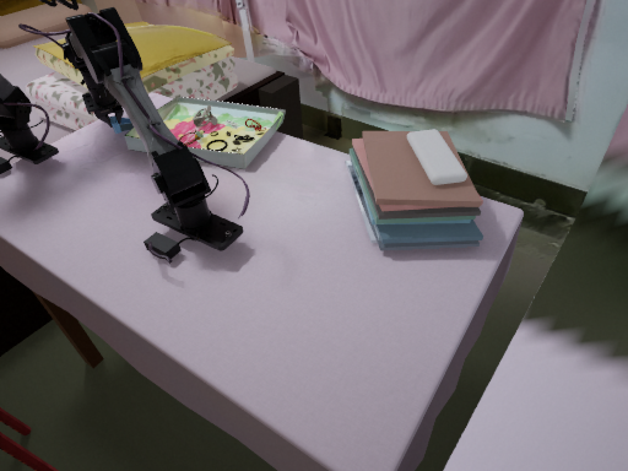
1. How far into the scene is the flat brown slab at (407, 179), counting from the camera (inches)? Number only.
33.9
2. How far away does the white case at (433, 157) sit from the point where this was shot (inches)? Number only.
34.4
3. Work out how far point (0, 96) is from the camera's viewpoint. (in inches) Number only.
41.3
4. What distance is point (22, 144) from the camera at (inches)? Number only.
44.5
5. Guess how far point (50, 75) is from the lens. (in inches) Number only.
75.4
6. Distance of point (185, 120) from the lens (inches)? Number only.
51.2
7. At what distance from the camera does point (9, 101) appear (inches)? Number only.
42.1
